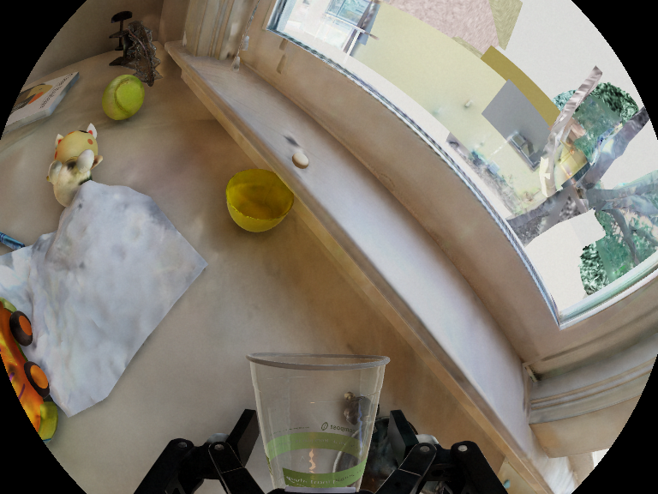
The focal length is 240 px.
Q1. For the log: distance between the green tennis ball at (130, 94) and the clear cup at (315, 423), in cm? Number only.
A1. 37.1

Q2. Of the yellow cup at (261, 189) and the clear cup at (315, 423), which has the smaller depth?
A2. clear cup

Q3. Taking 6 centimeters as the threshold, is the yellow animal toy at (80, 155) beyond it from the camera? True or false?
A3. True

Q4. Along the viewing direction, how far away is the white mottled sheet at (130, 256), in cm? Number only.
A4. 14.3

